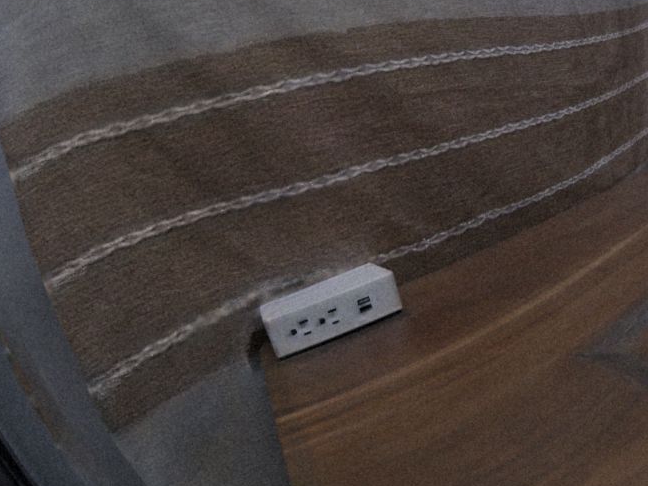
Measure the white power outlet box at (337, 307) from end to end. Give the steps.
Real span: about 13.8 cm
Edges: (268, 335), (395, 284)
Span in pixels = sqrt((395 - 268)^2 + (335 - 284)^2) = 137 px
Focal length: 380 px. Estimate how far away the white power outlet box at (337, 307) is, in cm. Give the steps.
Depth = focal length * real span / span in pixels = 380 * 13.8 / 137 = 38.3 cm
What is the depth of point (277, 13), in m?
0.355
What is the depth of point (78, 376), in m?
1.021
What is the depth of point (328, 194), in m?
0.406
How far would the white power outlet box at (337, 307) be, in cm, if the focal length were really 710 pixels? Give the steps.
Depth = focal length * real span / span in pixels = 710 * 13.8 / 137 = 71.5 cm
